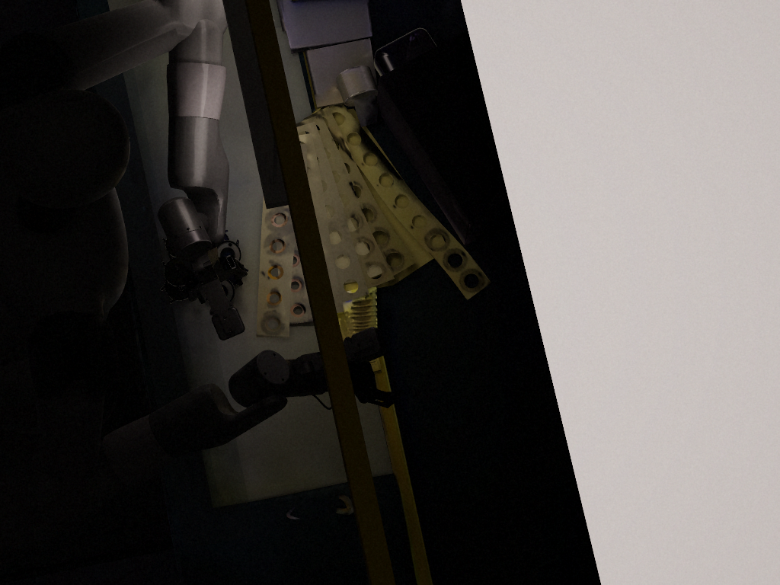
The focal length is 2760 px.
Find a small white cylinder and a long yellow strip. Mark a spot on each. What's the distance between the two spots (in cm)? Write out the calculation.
Small white cylinder: pixel (362, 81), depth ≈ 453.8 cm
Long yellow strip: pixel (407, 218), depth ≈ 453.7 cm
Difference in the image plane ≈ 23.7 cm
Depth difference = 453.8 − 453.7 = 0.1 cm
Total distance = √(difference in the image plane² + depth difference²) = √(23.7² + 0.1²) = 23.7 cm
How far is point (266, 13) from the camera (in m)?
3.662
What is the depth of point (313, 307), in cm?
353.4
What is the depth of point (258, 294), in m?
4.479
